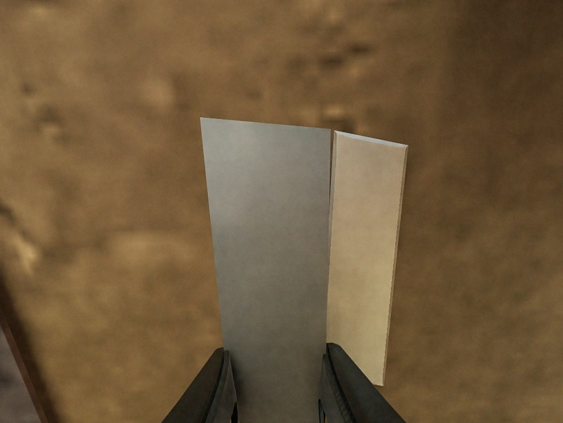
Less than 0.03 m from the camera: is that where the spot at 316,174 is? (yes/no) No
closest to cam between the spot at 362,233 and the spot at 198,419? The spot at 198,419
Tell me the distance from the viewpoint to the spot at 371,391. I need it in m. About 0.070 m
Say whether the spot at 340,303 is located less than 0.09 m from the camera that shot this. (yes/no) No
